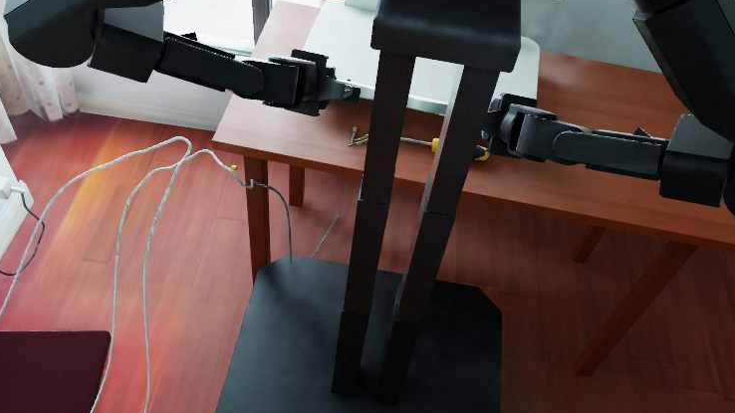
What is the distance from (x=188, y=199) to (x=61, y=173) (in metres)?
0.41

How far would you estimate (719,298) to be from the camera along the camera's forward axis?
1995mm

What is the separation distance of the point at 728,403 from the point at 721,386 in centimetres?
4.9

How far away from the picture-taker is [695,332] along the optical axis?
1.91 meters

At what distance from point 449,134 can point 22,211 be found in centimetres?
157.0

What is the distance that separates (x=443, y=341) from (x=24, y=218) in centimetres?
128.2

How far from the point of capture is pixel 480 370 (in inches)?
58.62

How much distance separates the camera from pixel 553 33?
5.919 ft

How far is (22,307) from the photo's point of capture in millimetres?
1755

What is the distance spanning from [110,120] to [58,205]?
377 millimetres

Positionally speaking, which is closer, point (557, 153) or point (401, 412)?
point (557, 153)

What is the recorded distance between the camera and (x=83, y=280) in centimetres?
182.4

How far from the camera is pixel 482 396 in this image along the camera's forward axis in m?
1.45

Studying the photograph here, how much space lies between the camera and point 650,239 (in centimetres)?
211.8

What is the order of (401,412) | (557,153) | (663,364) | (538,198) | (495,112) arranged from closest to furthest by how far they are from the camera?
(557,153)
(495,112)
(538,198)
(401,412)
(663,364)

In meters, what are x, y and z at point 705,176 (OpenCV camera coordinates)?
(0.441, -0.039, 0.852)

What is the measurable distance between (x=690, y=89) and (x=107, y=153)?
181.6 cm

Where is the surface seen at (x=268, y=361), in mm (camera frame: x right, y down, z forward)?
(-220, 345, 1454)

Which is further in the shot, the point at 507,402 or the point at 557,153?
the point at 507,402

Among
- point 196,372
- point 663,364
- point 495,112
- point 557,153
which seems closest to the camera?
point 557,153

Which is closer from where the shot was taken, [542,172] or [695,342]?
[542,172]

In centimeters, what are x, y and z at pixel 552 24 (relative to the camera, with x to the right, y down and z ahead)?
(50.1, -49.4, 178.3)

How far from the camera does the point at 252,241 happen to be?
1.56 meters
